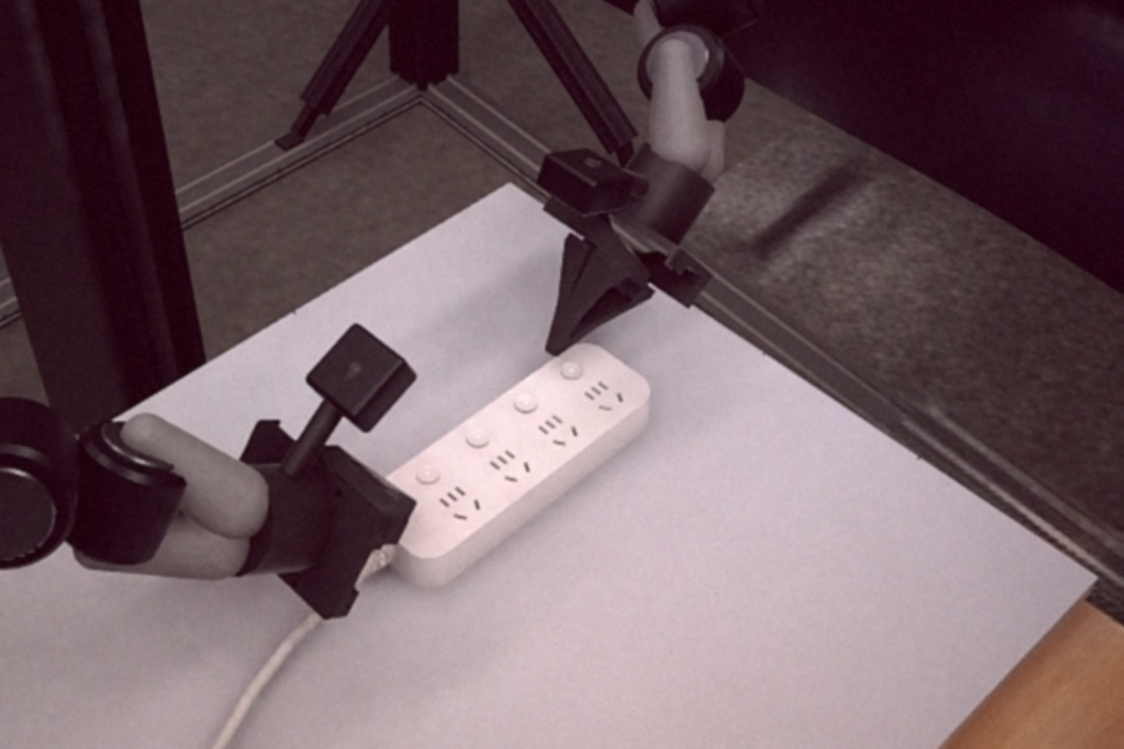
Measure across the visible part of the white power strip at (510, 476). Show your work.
Real size ≈ 7.3 cm
Opposite edges: (467, 421), (538, 513)
Size in the image = √((538 - 467)² + (513 - 421)²) = 116 px
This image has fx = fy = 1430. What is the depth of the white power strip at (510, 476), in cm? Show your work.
Depth = focal length · real size / size in the image = 1430 · 7.3 / 116 = 90.0 cm
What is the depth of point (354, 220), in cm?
207.1
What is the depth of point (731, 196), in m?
2.108
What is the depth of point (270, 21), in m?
2.437
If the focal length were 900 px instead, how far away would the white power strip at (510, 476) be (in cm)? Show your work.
Depth = focal length · real size / size in the image = 900 · 7.3 / 116 = 56.6 cm
